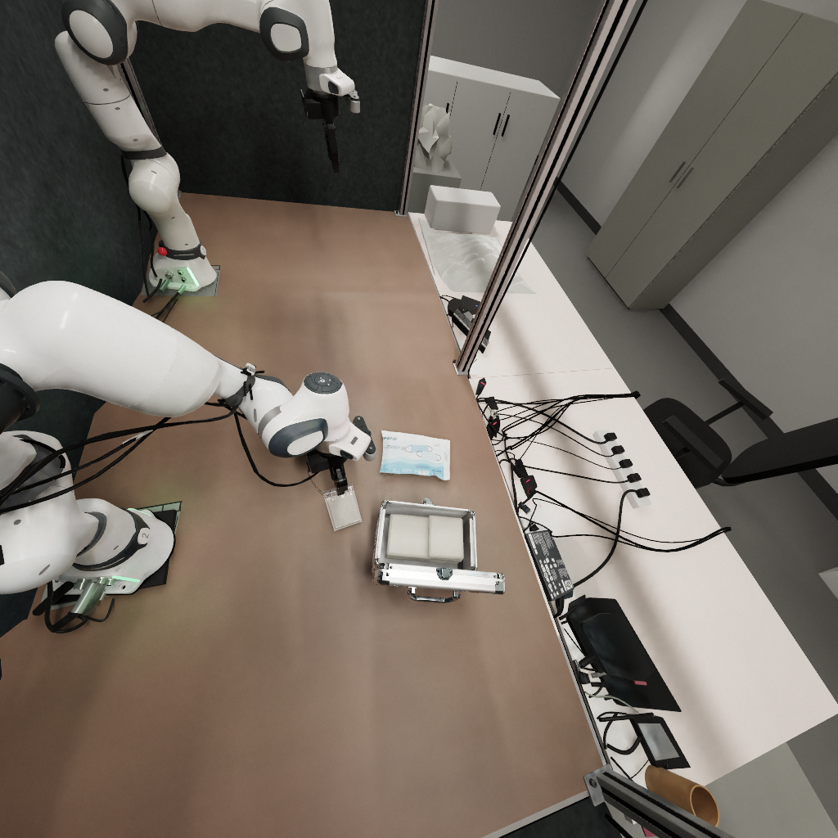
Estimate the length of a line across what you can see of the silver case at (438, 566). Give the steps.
Physical size: about 23.3 cm
Edges: (438, 505), (438, 603)
Apparent size = 603 - 505 = 98 px
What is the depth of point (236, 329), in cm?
119.8
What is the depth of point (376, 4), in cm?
125.7
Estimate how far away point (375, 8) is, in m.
1.265
